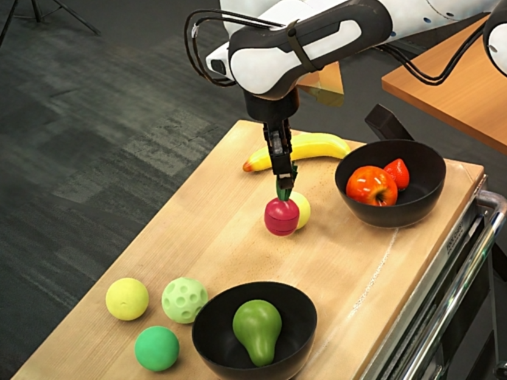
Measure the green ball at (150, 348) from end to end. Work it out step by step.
Actual size ≈ 6.0 cm
Endpoints: (134, 348), (179, 348)
Apparent size = 179 - 134 = 45 px
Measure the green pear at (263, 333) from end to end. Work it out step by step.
Actual size ≈ 7.6 cm
Endpoints: (244, 304), (274, 350)
Apparent size = sqrt((274 - 244)^2 + (350 - 304)^2) = 55 px
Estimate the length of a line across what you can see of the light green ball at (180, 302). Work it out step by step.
Actual size ≈ 6.5 cm
Endpoints: (169, 318), (197, 280)
Apparent size = sqrt((197 - 169)^2 + (318 - 280)^2) = 47 px
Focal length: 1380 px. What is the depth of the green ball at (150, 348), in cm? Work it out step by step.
Depth = focal length * actual size / apparent size = 1380 * 6.0 / 45 = 184.0 cm
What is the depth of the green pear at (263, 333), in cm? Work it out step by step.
Depth = focal length * actual size / apparent size = 1380 * 7.6 / 55 = 190.7 cm
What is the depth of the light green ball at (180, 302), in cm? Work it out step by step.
Depth = focal length * actual size / apparent size = 1380 * 6.5 / 47 = 190.9 cm
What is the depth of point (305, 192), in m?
2.177
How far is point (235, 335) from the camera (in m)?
1.912
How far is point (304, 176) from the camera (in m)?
2.213
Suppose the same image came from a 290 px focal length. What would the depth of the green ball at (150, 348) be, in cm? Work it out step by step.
Depth = focal length * actual size / apparent size = 290 * 6.0 / 45 = 38.7 cm
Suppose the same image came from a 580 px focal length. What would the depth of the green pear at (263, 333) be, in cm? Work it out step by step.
Depth = focal length * actual size / apparent size = 580 * 7.6 / 55 = 80.1 cm
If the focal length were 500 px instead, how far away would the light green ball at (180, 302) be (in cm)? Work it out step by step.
Depth = focal length * actual size / apparent size = 500 * 6.5 / 47 = 69.1 cm
